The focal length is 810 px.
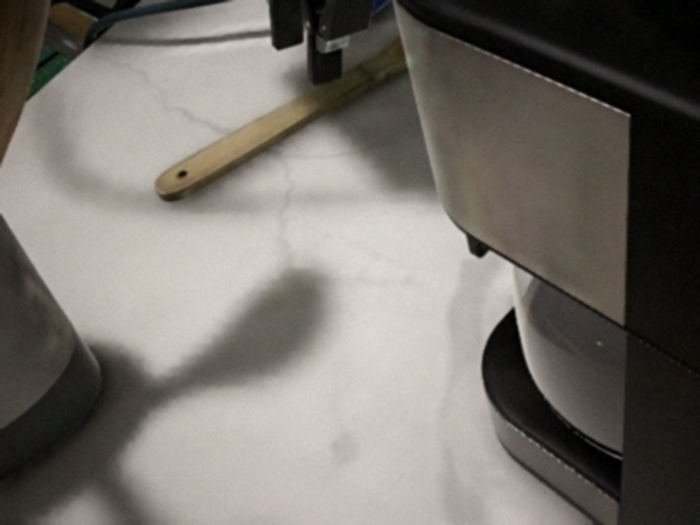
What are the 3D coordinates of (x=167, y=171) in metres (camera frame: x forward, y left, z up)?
(0.542, 0.122, 0.061)

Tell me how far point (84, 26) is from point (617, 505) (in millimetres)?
969

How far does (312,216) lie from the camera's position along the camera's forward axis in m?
0.499

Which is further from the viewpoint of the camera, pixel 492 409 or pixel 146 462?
pixel 146 462

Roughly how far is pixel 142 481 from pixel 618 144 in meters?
0.325

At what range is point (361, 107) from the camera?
552mm

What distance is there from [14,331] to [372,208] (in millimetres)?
216

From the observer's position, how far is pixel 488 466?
37.7 centimetres

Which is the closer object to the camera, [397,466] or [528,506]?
[528,506]

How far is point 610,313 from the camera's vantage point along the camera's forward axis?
0.211 meters

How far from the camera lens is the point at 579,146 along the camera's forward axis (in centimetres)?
17.3

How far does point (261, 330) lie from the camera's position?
45.4 centimetres

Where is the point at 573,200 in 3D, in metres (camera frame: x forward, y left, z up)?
(0.188, -0.052, 0.014)

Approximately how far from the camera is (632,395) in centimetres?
23.7

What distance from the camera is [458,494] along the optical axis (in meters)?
0.372

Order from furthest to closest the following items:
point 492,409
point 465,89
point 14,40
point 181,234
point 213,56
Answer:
point 213,56, point 181,234, point 492,409, point 14,40, point 465,89

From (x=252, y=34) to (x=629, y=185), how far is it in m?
0.508
